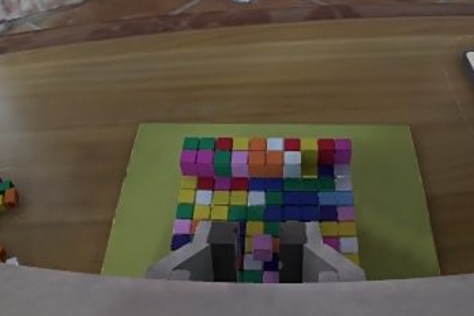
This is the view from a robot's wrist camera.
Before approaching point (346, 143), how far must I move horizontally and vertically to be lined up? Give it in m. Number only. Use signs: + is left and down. -0.04, -0.02
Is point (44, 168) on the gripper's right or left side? left
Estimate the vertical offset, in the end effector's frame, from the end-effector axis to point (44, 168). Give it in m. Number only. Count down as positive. 0.03
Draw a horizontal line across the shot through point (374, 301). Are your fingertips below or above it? above
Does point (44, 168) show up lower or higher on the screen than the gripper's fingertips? higher
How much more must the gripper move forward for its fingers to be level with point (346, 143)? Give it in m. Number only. 0.05
